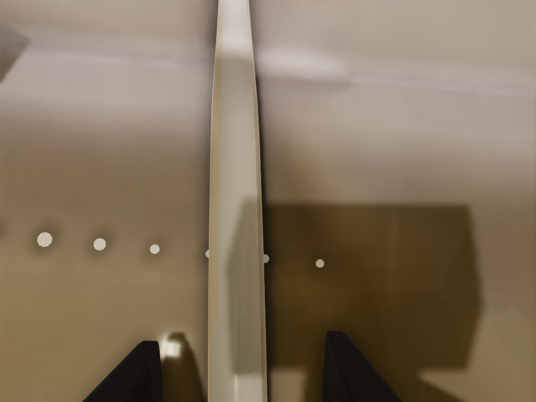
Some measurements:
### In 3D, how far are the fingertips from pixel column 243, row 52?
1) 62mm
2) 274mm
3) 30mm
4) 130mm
1

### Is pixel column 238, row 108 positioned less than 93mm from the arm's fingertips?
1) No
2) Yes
2

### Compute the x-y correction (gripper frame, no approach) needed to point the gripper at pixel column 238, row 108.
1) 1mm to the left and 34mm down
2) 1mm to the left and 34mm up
2

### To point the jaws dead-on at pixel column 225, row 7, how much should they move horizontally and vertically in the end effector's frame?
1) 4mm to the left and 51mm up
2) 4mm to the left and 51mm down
1

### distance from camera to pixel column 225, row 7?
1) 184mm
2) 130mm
2

